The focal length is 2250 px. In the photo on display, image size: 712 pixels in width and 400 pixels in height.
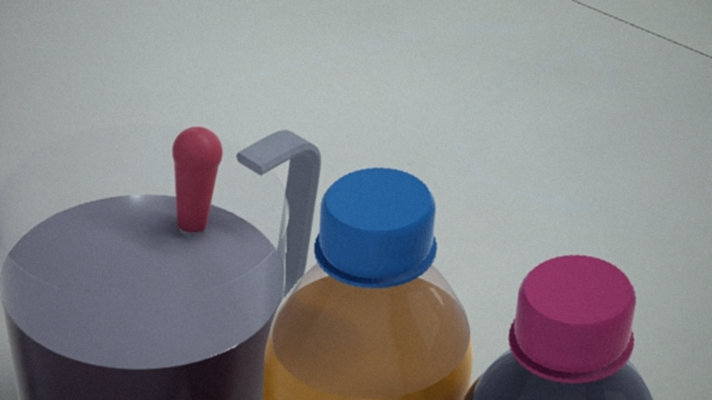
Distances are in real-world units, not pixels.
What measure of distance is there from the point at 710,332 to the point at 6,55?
0.333m

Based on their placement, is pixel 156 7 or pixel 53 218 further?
pixel 156 7

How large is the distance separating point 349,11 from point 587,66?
11.1 centimetres

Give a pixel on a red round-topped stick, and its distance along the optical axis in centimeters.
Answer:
(193, 161), 74.2 centimeters

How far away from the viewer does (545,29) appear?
101.1 cm

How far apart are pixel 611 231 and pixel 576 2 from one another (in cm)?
17.3

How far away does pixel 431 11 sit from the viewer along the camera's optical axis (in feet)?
3.342

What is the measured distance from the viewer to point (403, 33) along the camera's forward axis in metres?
1.002

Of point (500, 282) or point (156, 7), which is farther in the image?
point (156, 7)

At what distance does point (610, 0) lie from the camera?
103.3 centimetres

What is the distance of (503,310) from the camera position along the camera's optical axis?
84.8 cm

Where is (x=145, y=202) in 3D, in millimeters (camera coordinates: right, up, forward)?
(-72, -1, 772)

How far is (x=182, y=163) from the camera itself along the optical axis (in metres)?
0.744

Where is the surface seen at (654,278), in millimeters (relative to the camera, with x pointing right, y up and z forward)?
(115, -30, 868)

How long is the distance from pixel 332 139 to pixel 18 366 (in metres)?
0.238

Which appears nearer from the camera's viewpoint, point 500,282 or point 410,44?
point 500,282

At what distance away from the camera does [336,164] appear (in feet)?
3.017

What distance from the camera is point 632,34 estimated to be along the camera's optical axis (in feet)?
3.313
